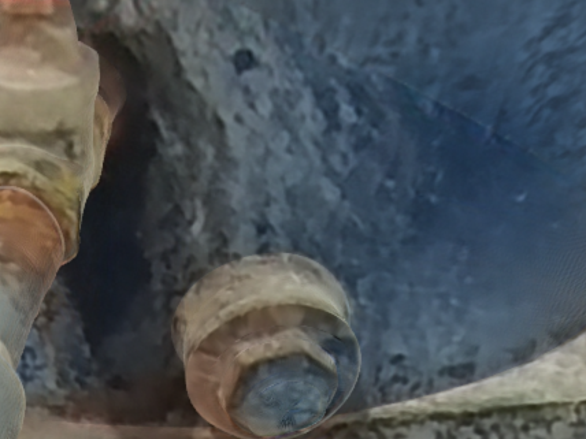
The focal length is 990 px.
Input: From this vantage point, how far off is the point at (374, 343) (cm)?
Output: 38.1 cm
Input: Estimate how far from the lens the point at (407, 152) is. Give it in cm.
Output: 34.0 cm
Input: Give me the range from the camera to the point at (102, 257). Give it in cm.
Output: 34.0 cm
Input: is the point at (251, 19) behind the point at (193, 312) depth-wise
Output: no
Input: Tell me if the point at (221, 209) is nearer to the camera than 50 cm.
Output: yes
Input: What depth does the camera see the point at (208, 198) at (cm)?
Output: 33.1 cm
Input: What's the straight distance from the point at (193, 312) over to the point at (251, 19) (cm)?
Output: 10.6 cm
